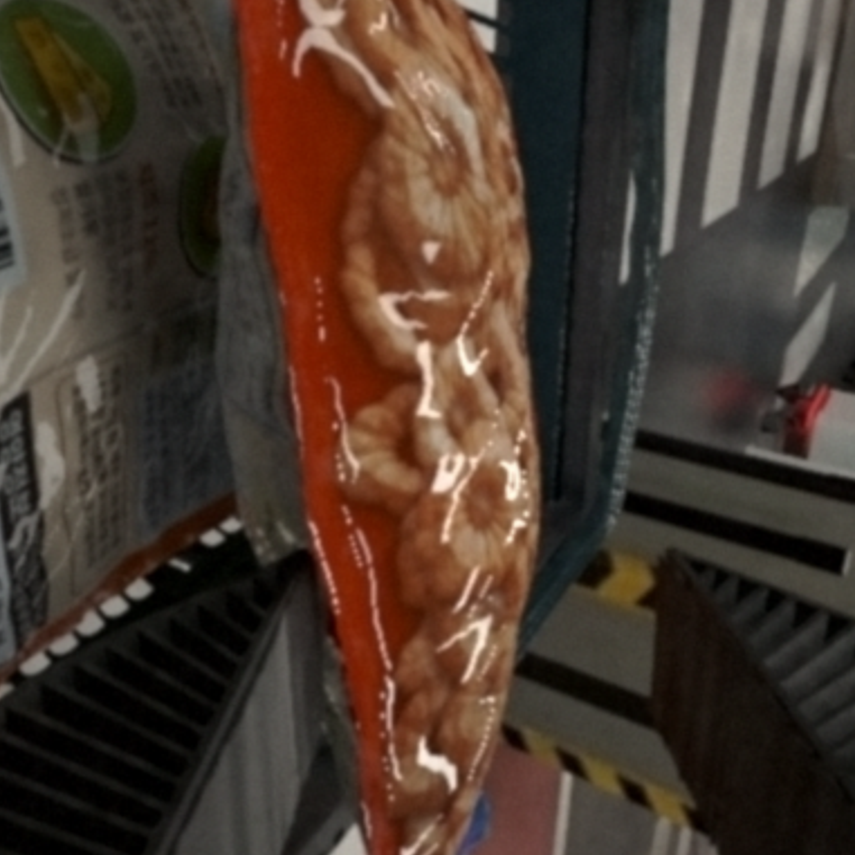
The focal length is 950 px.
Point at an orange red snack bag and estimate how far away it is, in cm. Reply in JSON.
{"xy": [364, 48], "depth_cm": 10.8}
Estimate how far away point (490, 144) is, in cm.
13.6
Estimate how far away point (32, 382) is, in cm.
17.1
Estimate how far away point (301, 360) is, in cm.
10.2
